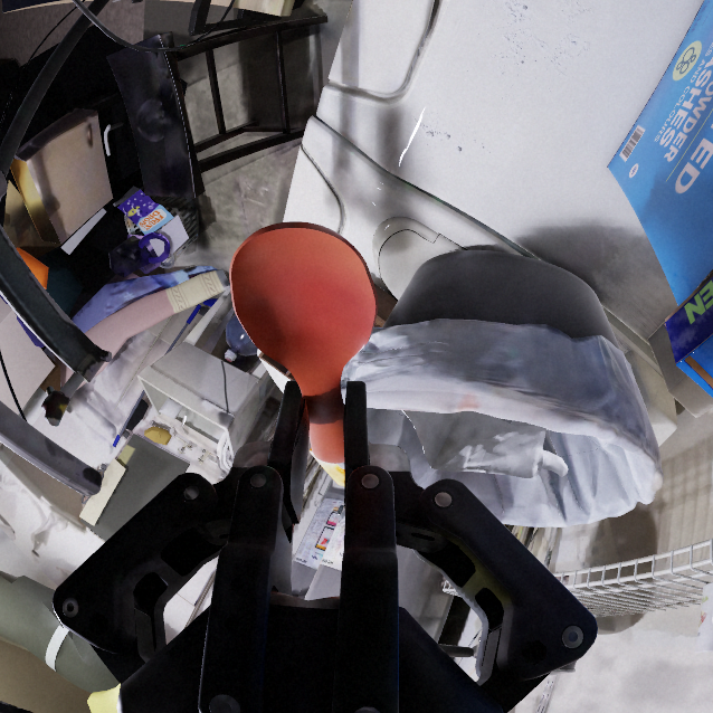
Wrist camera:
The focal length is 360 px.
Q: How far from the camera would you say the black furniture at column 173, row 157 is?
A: 75 cm
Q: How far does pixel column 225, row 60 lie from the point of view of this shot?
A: 106 cm
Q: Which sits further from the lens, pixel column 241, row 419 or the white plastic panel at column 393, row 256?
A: pixel column 241, row 419
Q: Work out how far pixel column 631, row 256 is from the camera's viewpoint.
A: 33 cm
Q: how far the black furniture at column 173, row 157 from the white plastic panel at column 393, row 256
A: 72 cm
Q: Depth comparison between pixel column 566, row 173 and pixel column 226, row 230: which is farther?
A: pixel column 226, row 230
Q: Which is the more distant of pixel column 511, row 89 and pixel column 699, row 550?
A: pixel column 699, row 550
